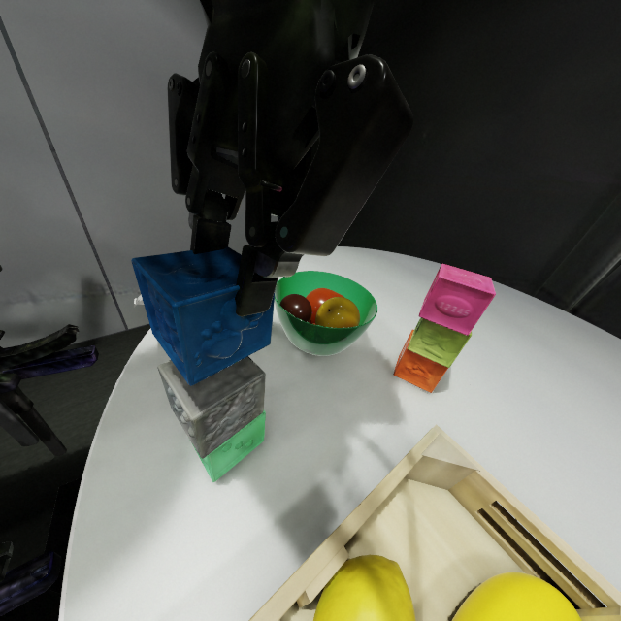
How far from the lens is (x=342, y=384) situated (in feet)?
0.999

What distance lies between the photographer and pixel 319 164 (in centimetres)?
7.2

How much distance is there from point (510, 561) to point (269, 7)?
37.1cm

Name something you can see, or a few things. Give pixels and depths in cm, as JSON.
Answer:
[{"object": "blue block", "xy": [196, 344], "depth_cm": 11.2}, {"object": "pink block", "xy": [459, 295], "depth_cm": 23.8}, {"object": "orange block", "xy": [428, 375], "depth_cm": 30.4}, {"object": "olive green block", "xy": [429, 344], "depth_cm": 28.3}, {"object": "mint green block", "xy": [237, 446], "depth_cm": 19.6}]

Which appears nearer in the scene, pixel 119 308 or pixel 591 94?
pixel 591 94

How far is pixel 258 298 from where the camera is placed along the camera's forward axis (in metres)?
0.120

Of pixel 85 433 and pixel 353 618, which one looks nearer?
pixel 353 618

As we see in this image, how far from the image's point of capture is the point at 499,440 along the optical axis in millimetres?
273

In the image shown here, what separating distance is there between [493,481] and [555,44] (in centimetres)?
107.9

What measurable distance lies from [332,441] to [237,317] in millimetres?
194

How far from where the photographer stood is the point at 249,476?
0.673 feet

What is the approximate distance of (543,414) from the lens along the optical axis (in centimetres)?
31.5

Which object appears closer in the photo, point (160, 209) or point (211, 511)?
point (211, 511)

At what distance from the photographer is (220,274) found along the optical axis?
0.122 m

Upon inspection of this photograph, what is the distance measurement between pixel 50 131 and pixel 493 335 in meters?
1.493

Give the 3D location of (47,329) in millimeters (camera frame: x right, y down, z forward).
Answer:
(-1247, 90, 1063)

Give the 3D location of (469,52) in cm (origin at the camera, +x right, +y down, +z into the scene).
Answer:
(51.7, -83.9, 73.2)

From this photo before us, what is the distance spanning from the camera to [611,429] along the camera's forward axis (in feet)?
1.025
